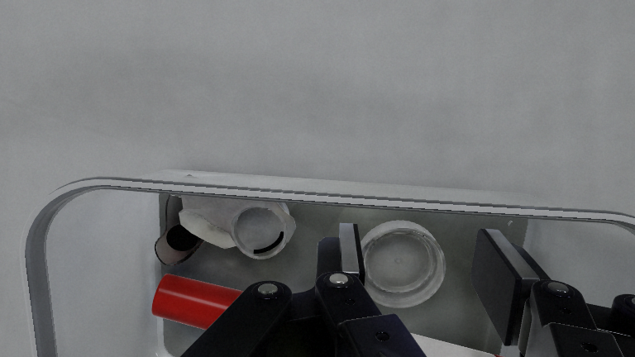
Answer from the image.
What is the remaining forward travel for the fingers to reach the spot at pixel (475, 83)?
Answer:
0.8 centimetres
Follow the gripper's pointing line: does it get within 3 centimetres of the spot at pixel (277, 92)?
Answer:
No
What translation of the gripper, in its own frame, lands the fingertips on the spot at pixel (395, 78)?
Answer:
Left 0.8 centimetres, up 5.9 centimetres and forward 0.8 centimetres
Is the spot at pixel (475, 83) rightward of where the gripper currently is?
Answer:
Yes
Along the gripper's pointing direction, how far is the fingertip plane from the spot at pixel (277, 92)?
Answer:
0.7 centimetres
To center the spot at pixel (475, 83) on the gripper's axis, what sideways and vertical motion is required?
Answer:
Right 1.8 centimetres and up 5.8 centimetres
